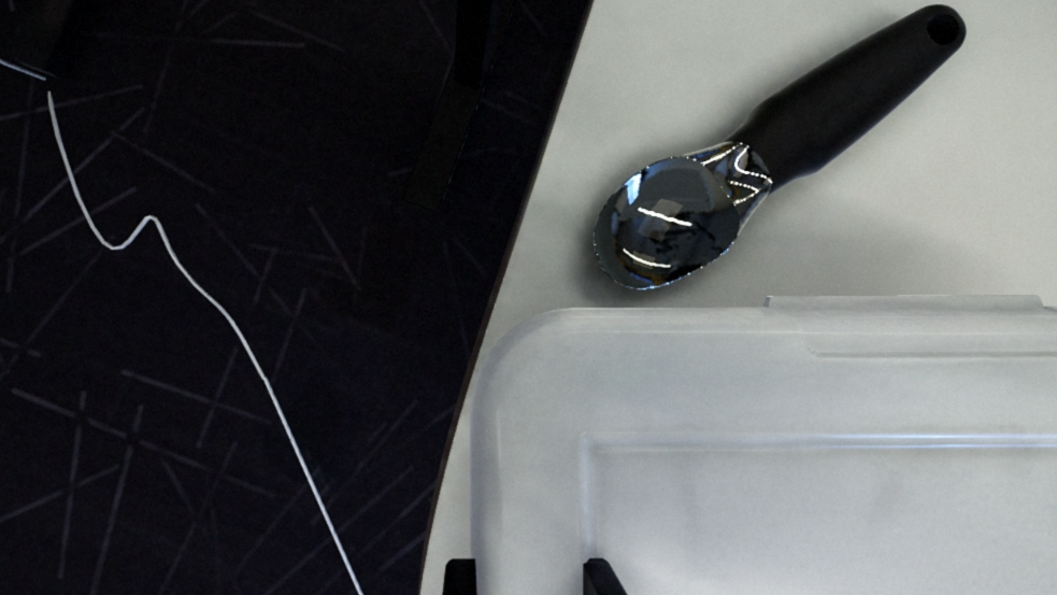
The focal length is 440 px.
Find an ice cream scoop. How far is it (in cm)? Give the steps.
Pixel: (697, 188)
Edge pixels: (599, 261), (960, 48)
Apparent size = sqrt((960 - 599)^2 + (261 - 48)^2) = 419 px
Actual size ≈ 17.0 cm
Distance = focal length * actual size / apparent size = 440 * 17.0 / 419 = 17.9 cm
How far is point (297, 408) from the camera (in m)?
0.898
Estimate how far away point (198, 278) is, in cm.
90.2
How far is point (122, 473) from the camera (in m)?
0.870
